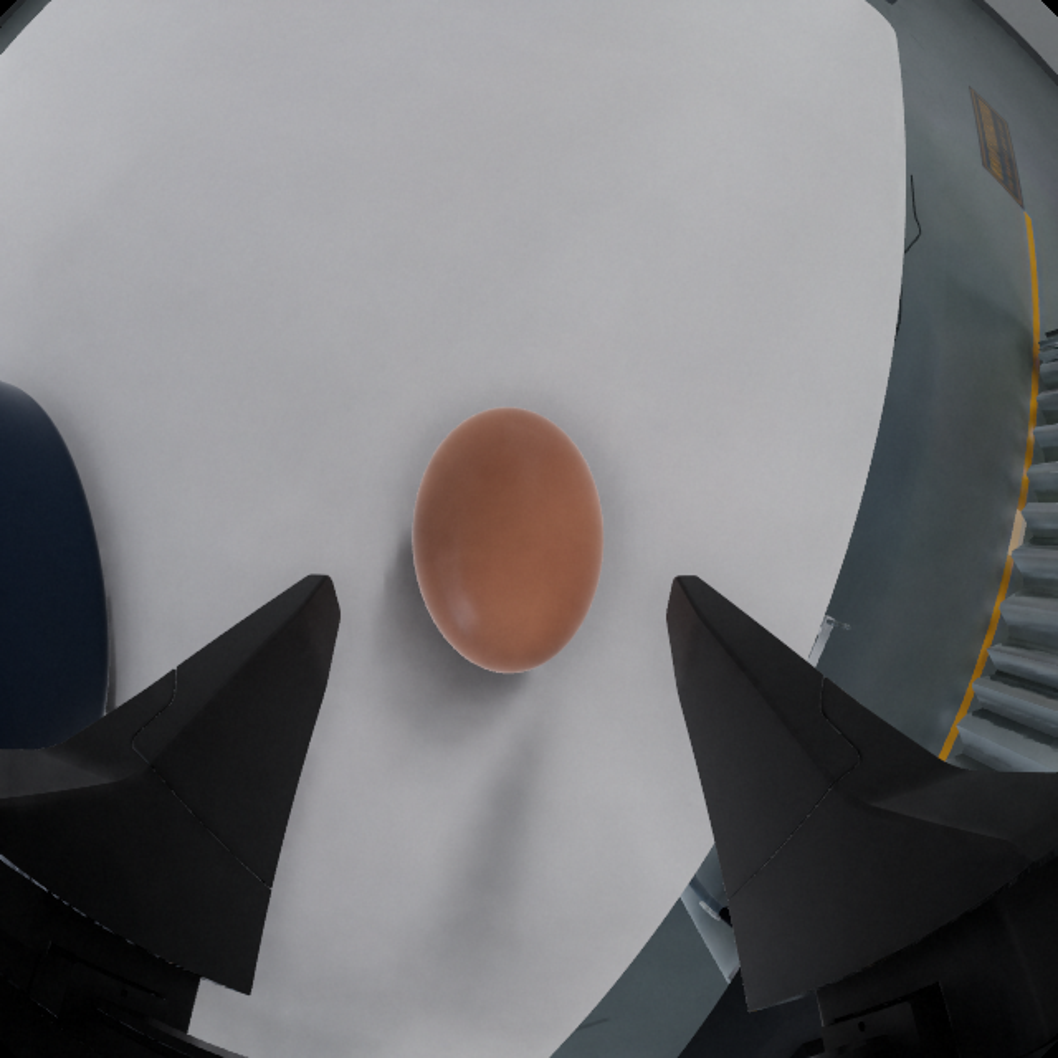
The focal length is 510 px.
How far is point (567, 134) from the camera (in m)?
0.132
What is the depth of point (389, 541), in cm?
13.0
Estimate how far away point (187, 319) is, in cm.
12.3
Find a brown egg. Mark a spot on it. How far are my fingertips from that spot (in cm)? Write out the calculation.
Where the fingertips would meet: at (500, 600), depth ~ 9.1 cm
Brown egg: at (526, 478), depth ~ 9.2 cm
Ahead = object depth - fingertip depth = 9.2 - 9.1 = 0.1 cm
Right of the fingertips ~ 0.5 cm
Down from the fingertips ~ -2.2 cm
Straight-line distance = sqrt(ahead**2 + right**2 + down**2) = sqrt(0.1**2 + 0.5**2 + (-2.2)**2) = 2.3 cm
